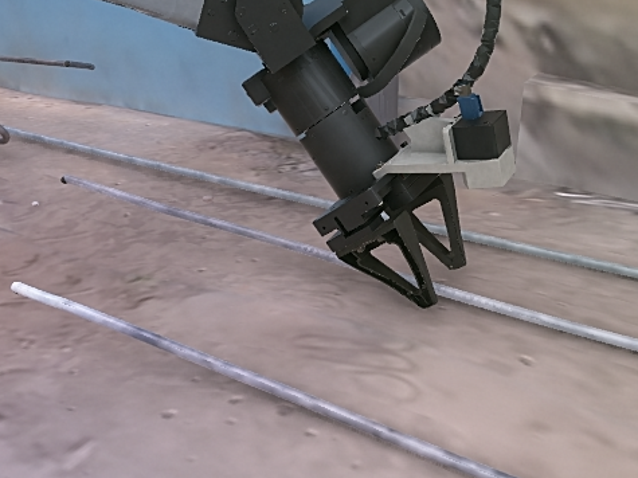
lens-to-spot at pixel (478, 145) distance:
50.5 centimeters.
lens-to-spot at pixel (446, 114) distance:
86.2 centimeters.
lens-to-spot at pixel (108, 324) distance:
56.3 centimeters.
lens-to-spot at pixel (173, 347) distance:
53.1 centimeters.
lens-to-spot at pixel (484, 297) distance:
57.0 centimeters.
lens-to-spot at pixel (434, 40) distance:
55.8 centimeters.
